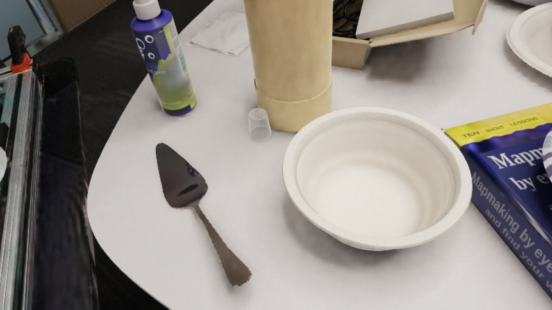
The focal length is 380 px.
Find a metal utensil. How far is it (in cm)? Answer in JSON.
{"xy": [184, 193], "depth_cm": 41.8}
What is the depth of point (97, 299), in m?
0.357
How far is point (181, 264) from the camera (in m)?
0.360
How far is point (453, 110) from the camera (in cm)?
44.6
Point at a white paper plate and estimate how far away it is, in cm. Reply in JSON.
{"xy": [538, 34], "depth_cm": 51.8}
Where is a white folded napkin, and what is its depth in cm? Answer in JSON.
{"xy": [218, 34], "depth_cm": 65.2}
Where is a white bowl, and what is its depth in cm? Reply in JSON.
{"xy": [358, 153], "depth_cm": 40.4}
